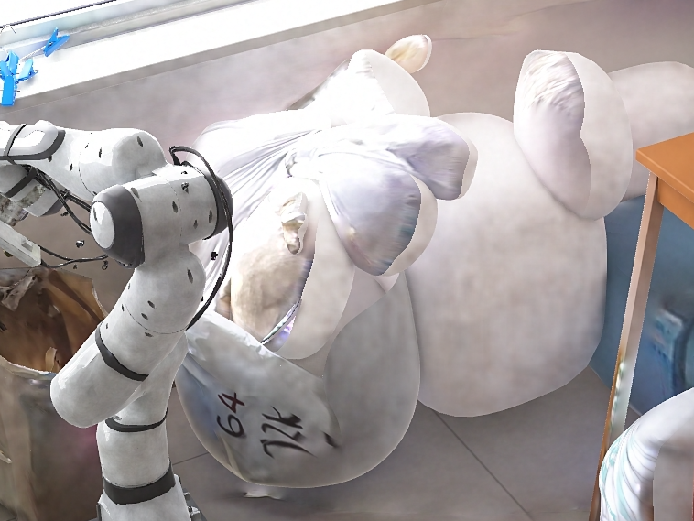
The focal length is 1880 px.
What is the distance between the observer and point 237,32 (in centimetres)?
354.7

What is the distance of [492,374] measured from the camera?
347.4 centimetres

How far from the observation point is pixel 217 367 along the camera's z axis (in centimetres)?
334.2

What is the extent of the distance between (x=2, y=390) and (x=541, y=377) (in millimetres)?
1002

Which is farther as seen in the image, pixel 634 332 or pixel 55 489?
pixel 55 489

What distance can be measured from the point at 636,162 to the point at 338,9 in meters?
0.665

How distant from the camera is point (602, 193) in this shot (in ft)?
11.177

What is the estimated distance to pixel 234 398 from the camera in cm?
337.0

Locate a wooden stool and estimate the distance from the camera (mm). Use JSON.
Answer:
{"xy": [682, 164], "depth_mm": 2968}

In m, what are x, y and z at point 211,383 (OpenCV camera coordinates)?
(-0.244, 0.222, 3.391)

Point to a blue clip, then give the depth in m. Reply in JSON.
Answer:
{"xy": [8, 91], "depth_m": 3.353}

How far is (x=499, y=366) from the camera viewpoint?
347.0 cm

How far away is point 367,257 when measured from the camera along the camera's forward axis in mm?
3264

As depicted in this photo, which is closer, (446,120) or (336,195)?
(336,195)

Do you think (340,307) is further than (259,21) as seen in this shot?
No

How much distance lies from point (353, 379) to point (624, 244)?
0.618 m

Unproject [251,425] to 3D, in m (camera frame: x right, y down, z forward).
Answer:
(-0.171, 0.295, 3.361)

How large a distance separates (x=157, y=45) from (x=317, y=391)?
2.457 ft

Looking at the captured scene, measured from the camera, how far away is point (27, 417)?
3.302 meters
